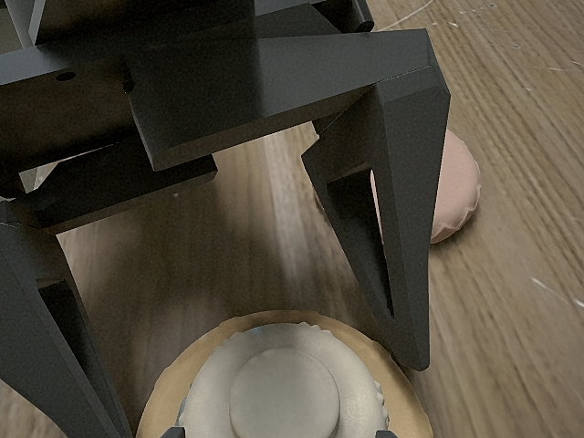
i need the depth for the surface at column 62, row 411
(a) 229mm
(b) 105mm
(b)
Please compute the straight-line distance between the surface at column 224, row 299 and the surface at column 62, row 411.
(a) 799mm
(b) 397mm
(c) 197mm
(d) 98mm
(d)
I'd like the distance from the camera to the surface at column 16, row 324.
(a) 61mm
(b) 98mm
(b)
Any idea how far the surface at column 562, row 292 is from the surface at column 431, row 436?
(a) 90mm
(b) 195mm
(a)
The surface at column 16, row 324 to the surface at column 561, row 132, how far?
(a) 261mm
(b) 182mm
(a)
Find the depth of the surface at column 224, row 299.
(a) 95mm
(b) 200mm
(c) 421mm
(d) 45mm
(b)
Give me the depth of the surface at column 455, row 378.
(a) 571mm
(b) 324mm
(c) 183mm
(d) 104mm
(c)
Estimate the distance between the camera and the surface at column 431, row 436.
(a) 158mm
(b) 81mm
(a)
